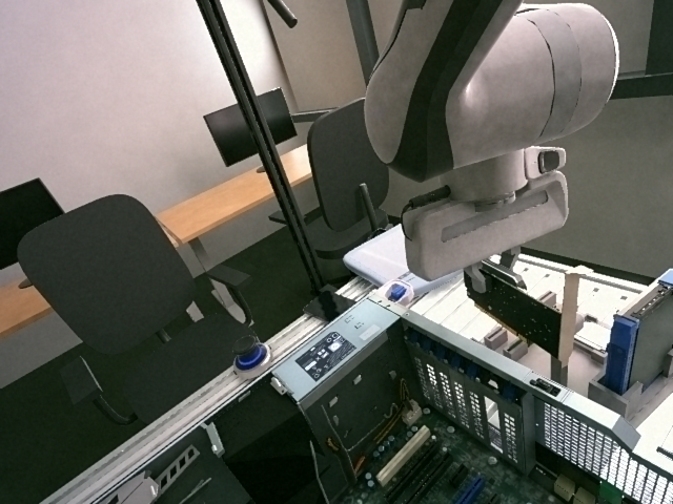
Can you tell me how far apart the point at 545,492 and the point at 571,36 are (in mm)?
422

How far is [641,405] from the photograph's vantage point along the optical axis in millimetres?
426

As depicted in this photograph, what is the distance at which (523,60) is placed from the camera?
227mm

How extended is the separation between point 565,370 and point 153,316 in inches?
57.39

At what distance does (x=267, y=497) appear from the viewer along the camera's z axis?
385 mm

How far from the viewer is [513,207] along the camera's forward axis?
0.39m

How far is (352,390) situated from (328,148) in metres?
1.25

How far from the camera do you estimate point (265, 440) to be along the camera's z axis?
36.5 cm

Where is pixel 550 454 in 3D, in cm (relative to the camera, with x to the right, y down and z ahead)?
(22.4, 21.2, 37.1)

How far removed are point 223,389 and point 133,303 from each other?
95.6 centimetres

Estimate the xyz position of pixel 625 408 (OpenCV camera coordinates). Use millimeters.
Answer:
(323, 176, 397)

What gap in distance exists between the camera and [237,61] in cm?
63.7

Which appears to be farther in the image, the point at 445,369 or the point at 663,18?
the point at 663,18

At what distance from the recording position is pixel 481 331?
1.978 feet

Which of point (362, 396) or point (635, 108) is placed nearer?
point (362, 396)

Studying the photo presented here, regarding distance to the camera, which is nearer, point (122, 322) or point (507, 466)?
point (507, 466)

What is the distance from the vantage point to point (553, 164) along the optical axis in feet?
1.23
